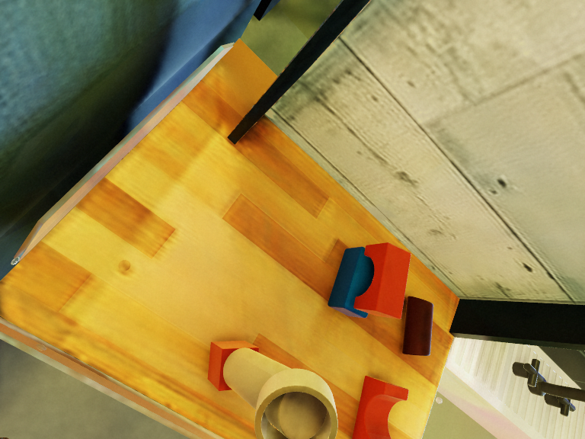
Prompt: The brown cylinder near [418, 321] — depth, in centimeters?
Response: roughly 34.6 cm

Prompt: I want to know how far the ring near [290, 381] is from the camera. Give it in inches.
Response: roughly 6.3 in

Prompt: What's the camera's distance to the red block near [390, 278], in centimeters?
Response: roughly 28.9 cm

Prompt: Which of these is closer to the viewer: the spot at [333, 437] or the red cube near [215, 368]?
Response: the spot at [333, 437]

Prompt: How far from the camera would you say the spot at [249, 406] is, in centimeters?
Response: roughly 27.3 cm

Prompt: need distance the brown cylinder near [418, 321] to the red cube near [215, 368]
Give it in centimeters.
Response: roughly 21.2 cm

